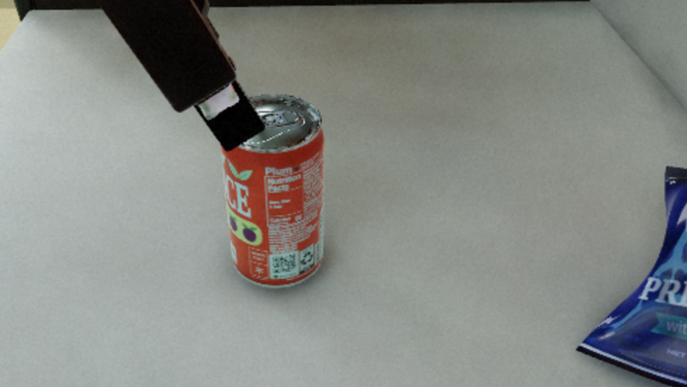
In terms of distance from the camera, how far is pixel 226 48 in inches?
25.15

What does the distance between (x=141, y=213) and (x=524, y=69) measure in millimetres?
365

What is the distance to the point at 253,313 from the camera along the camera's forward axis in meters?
0.392

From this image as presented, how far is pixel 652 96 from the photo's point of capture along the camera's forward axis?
0.588 metres

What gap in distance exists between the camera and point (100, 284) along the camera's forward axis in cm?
40.5

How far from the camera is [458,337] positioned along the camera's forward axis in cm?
38.4

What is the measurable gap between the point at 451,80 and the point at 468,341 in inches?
11.21

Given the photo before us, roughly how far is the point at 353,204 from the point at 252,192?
124 mm

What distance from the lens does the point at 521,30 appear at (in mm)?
681

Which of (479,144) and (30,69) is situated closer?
(479,144)

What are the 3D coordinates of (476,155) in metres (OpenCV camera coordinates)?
(0.100, -0.029, 0.516)

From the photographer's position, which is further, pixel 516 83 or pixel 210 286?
pixel 516 83

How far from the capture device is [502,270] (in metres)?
0.425

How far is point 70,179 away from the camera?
1.578 ft

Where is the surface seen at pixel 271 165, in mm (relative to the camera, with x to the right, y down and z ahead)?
(-37, -14, 345)

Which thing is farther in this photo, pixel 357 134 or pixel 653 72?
pixel 653 72

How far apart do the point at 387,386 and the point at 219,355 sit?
91mm
